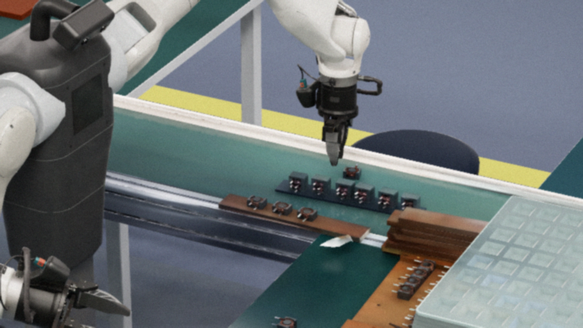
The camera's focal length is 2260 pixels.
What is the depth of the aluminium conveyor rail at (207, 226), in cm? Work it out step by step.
Actual span ≈ 9.6 cm
Edges: (203, 243), (215, 196)
Span in pixels = √((215 - 203)² + (243 - 196)²) = 49 px
Distance from the camera = focal length × actual span / span in pixels = 2260 × 9.6 / 49 = 442.8 cm
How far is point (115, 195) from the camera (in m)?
4.51
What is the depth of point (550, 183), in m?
4.49
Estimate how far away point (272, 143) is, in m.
4.65
